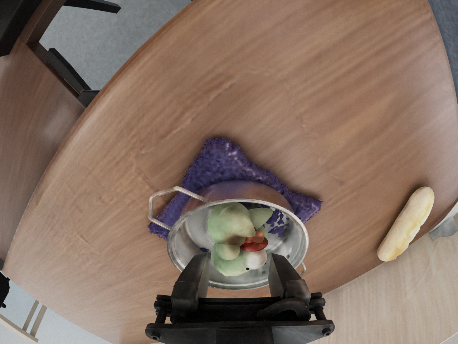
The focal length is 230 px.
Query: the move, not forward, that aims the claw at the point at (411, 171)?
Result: 6.5 inches right and 2.5 inches up.
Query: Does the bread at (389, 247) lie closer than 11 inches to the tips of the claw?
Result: Yes.
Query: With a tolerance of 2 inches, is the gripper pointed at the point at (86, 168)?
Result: No.
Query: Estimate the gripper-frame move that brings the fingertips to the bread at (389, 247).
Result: 6.6 inches right, 0.8 inches down and 1.5 inches forward.
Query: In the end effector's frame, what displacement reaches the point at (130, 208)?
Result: 3.7 inches left, 1.1 inches up and 1.7 inches forward.
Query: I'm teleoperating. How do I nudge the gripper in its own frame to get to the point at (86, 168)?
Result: 5.1 inches left, 2.6 inches up and 1.2 inches forward.
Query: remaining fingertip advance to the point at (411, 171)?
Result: Around 1.1 inches.
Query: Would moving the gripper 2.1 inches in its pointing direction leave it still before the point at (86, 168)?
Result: No.
